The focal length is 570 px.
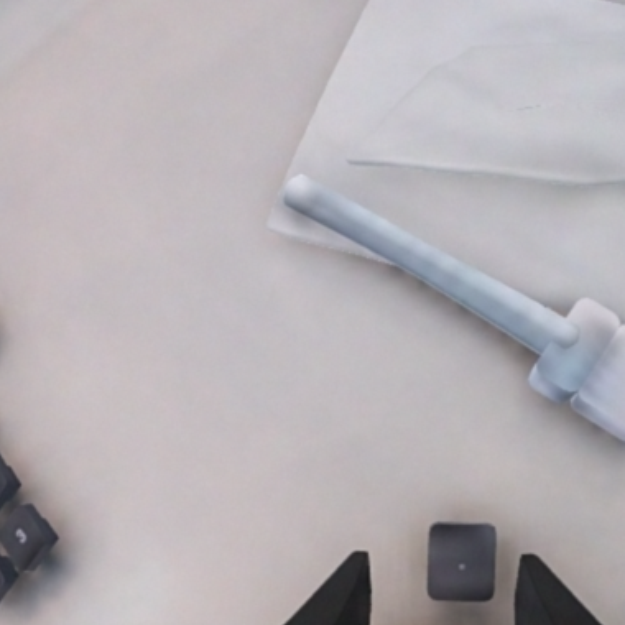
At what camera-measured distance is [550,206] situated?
0.146 meters

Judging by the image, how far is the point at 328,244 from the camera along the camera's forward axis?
158mm

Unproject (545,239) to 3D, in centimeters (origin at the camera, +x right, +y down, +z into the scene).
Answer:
(6.2, -2.1, 14.4)

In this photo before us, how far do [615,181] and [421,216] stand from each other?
55 mm

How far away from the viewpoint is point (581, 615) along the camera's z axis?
66 mm

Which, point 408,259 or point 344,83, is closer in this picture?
point 408,259

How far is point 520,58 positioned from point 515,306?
87mm

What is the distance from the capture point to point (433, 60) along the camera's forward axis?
0.555ft

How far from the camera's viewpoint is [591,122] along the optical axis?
0.474 feet

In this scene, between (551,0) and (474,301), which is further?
(551,0)

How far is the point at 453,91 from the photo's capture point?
162 millimetres

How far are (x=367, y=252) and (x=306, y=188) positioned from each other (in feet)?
0.083

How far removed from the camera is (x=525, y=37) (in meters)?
0.166

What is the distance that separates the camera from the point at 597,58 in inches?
6.06

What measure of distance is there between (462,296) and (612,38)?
0.365 feet

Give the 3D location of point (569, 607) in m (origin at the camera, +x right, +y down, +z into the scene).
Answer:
(0.037, 0.044, 0.069)

